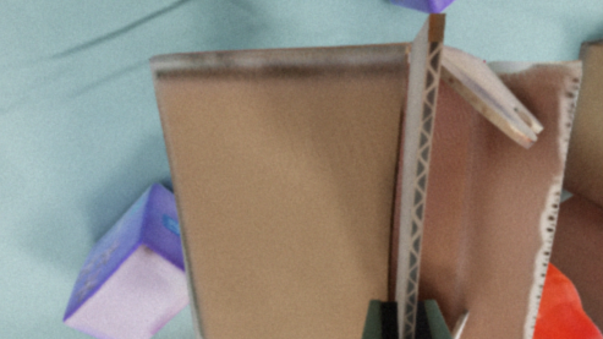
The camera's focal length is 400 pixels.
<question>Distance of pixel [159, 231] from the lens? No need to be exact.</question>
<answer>Roughly 15 inches.</answer>
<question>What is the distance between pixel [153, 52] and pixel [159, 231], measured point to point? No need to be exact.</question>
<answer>approx 7 inches</answer>
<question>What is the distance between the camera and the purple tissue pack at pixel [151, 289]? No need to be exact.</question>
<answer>It's 14 inches away.</answer>
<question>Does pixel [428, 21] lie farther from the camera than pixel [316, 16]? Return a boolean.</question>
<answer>False</answer>
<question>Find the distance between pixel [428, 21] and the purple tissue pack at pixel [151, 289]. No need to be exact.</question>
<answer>About 14 inches apart.</answer>
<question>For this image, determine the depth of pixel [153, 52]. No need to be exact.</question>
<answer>About 17 inches from the camera.</answer>
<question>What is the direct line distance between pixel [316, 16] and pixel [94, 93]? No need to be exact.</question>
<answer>Roughly 9 inches.</answer>
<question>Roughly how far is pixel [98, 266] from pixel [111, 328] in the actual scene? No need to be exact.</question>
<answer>They're about 2 inches apart.</answer>
